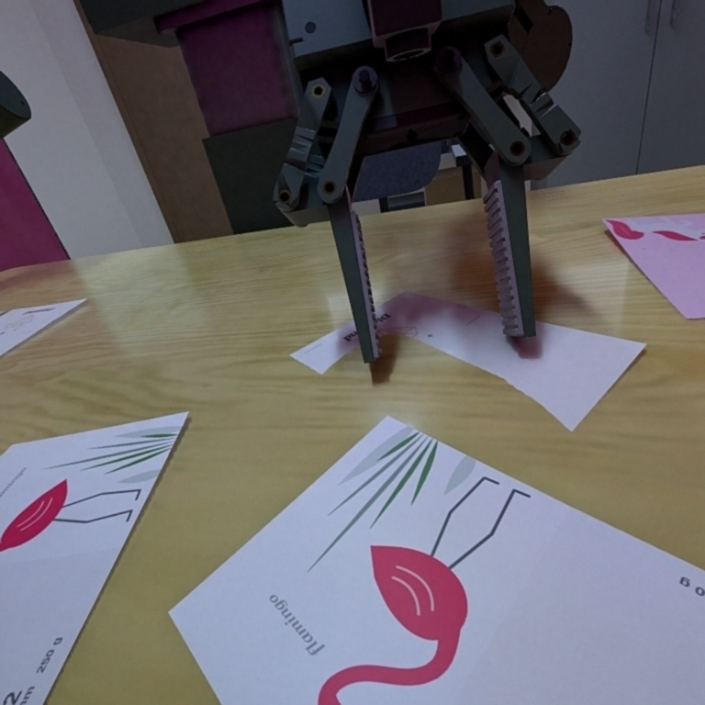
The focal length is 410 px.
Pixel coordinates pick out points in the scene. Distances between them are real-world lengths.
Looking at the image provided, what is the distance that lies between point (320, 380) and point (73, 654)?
129 millimetres

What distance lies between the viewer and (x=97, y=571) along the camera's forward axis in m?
0.131

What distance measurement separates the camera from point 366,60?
0.177 m

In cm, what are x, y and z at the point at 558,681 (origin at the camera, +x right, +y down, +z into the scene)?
(4.3, 6.8, 8.6)

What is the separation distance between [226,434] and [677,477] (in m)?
0.162

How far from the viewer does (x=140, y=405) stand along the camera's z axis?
0.708 ft

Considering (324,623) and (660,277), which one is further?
(660,277)

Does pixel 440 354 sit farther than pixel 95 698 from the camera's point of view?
Yes

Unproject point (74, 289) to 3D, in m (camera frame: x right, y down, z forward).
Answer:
(-0.309, -0.070, 0.458)

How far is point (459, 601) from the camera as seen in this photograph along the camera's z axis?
0.102m

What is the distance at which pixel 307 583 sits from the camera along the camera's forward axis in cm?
11.4

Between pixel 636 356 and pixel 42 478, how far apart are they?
25.5 cm

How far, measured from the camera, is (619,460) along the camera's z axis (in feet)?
0.426

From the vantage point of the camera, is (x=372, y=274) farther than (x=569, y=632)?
Yes

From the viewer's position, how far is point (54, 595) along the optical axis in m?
0.127

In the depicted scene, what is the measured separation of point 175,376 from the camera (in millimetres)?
235

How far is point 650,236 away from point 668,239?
1.0 cm

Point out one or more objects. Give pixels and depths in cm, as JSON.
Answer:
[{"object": "white diamond card", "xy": [593, 360], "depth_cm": 17.2}]
